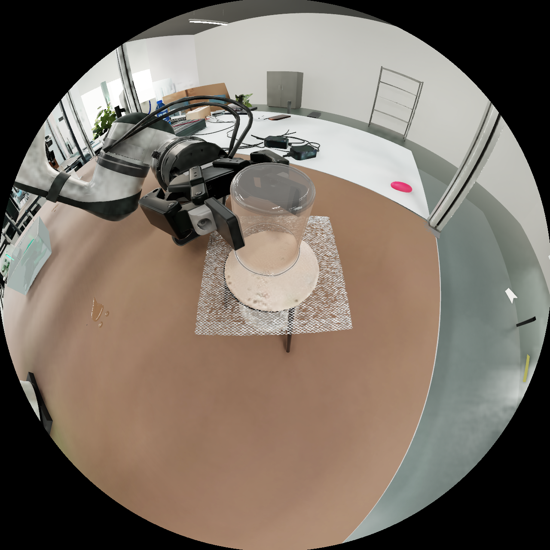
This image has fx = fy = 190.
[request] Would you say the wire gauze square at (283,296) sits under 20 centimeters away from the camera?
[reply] yes
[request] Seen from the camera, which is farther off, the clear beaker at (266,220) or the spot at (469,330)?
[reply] spot at (469,330)
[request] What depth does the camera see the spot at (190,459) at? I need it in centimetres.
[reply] 15.6
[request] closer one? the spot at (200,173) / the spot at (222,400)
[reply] spot at (200,173)
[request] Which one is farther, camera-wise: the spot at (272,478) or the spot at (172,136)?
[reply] spot at (172,136)
